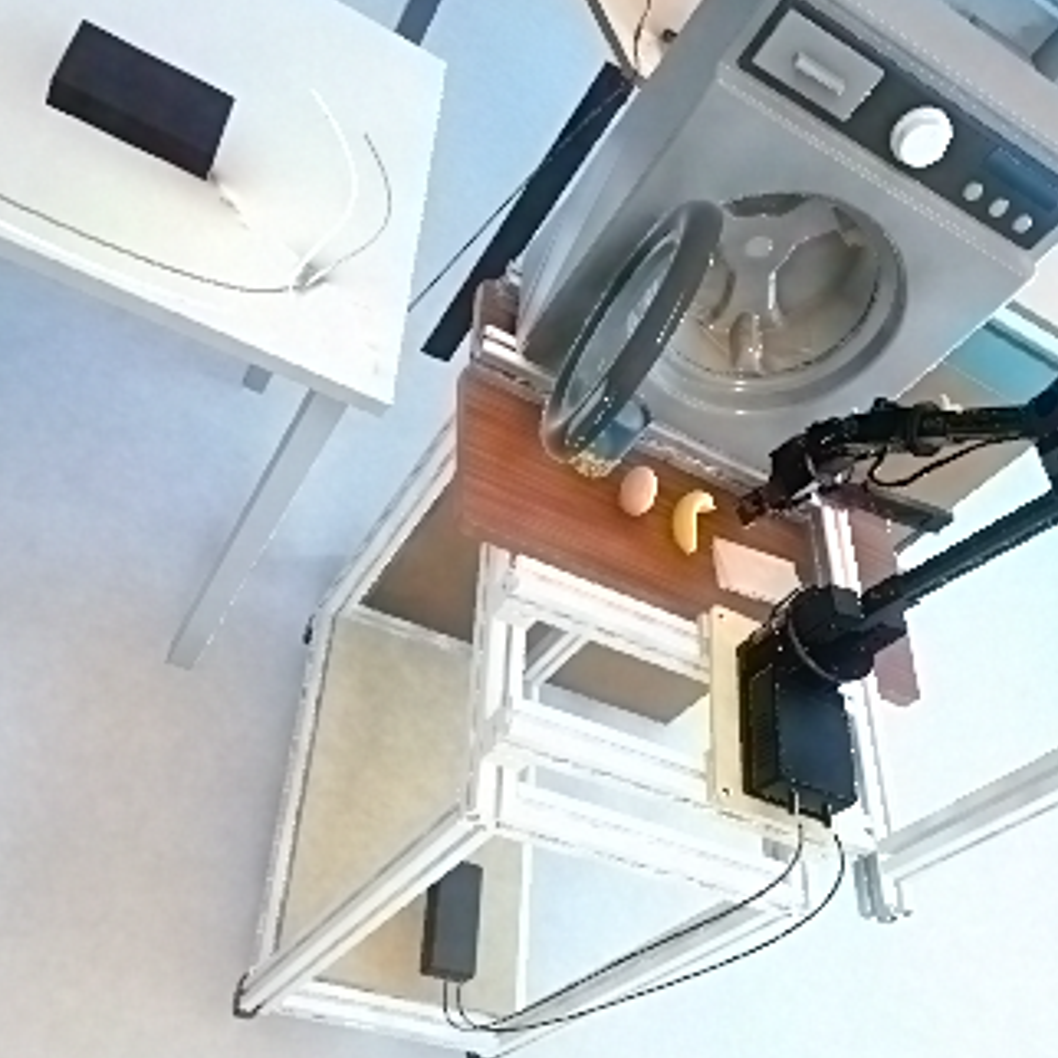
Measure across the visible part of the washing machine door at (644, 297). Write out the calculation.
Physical span ≈ 24.1 cm
Edge pixels: (562, 462), (695, 197)
Apparent span = √((695 - 562)² + (462 - 197)²) = 297 px
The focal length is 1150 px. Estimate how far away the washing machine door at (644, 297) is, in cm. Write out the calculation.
Depth = focal length · physical span / apparent span = 1150 · 24.1 / 297 = 93.3 cm
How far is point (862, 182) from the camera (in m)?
1.031
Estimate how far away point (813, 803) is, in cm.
102.9
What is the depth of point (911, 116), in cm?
98.9
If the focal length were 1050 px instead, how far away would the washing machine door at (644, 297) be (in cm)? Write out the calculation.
Depth = focal length · physical span / apparent span = 1050 · 24.1 / 297 = 85.2 cm
